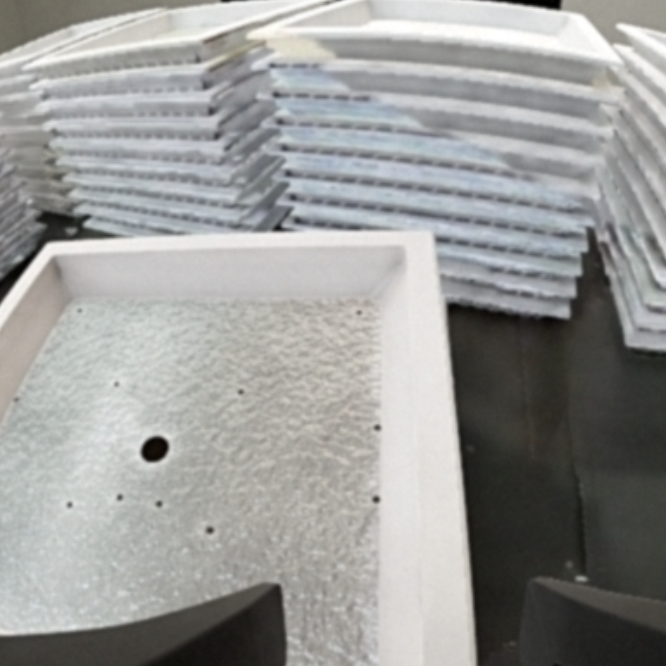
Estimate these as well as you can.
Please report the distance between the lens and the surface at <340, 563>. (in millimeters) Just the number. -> 125
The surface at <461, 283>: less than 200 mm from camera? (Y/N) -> N
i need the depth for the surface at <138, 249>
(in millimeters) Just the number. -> 207
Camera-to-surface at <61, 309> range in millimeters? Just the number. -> 212
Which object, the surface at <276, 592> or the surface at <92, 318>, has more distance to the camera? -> surface at <92, 318>
